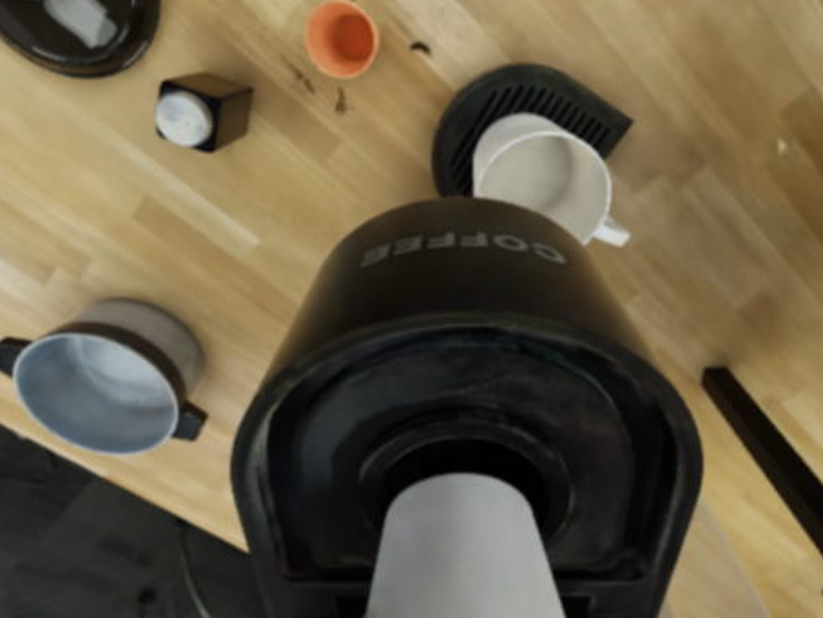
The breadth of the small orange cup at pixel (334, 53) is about 4.8 cm.
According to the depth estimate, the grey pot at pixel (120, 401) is 45.5 cm from the camera.
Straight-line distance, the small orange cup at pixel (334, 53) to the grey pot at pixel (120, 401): 37.6 cm.
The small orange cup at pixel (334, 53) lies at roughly 31.7 cm from the camera.
